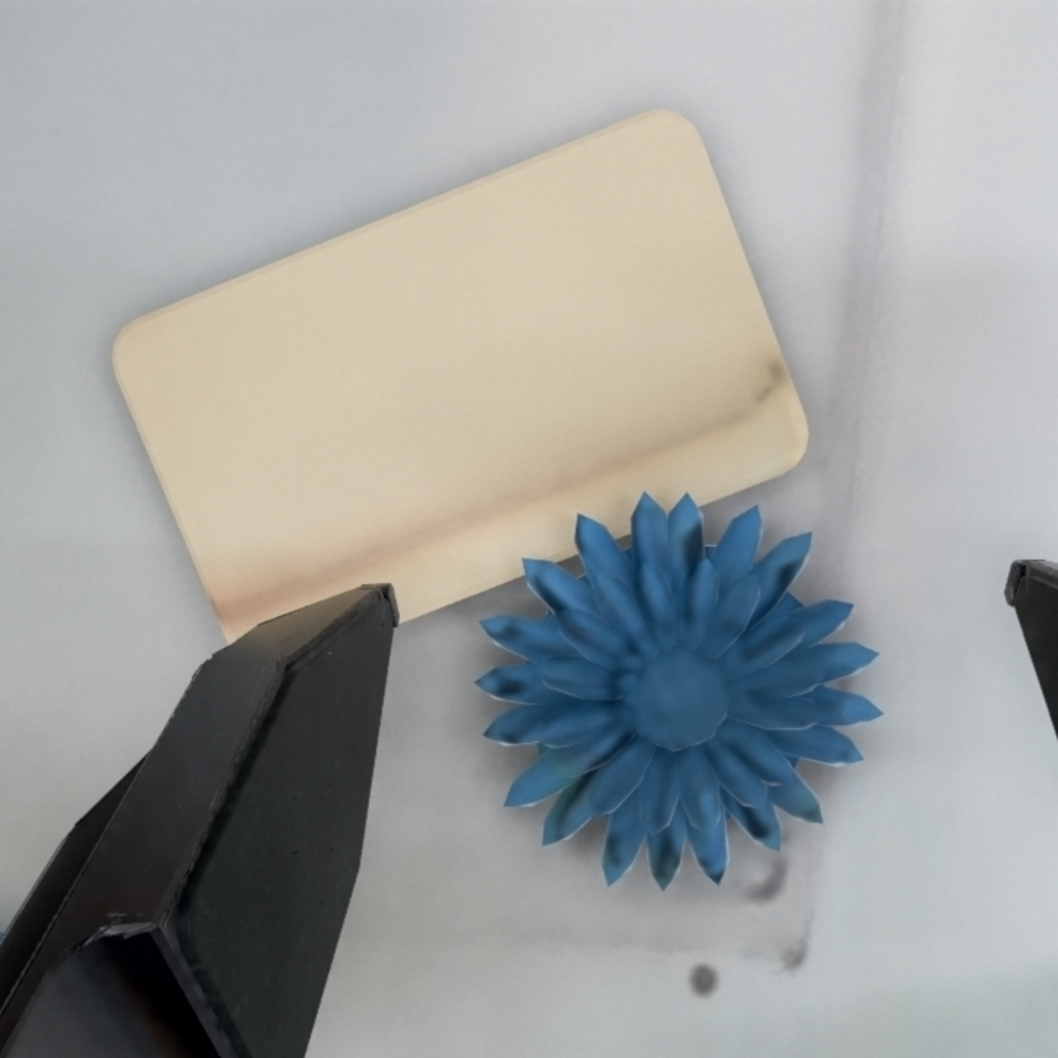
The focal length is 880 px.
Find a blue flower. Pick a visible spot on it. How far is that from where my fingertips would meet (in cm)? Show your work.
Where the fingertips would meet: pixel (699, 587), depth ≈ 10.5 cm
Blue flower: pixel (714, 648), depth ≈ 12.3 cm
Forward = object depth − fingertip depth = 12.3 − 10.5 = 1.8 cm
Right of the fingertips ≈ 0.4 cm
Down from the fingertips ≈ 0.9 cm
Straight-line distance = √(forward² + right² + down²) = √(1.8² + 0.4² + 0.9²) = 2.1 cm
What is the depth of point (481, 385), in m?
0.126
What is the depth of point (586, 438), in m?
0.127
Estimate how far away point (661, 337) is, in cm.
12.6
